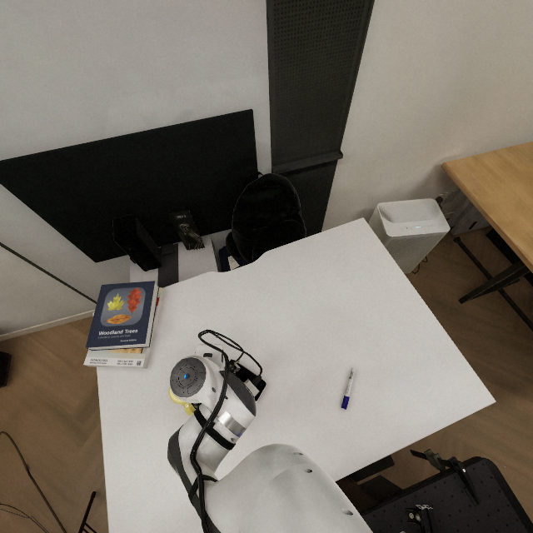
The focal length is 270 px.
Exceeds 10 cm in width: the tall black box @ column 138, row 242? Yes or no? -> yes
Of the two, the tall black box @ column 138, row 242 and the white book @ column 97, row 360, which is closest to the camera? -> white book
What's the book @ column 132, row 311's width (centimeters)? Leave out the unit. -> 21.1
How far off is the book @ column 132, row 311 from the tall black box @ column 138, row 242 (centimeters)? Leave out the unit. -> 31.2
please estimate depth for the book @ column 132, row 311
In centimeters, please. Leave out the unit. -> 96.4
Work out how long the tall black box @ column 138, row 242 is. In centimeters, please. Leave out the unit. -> 30.1
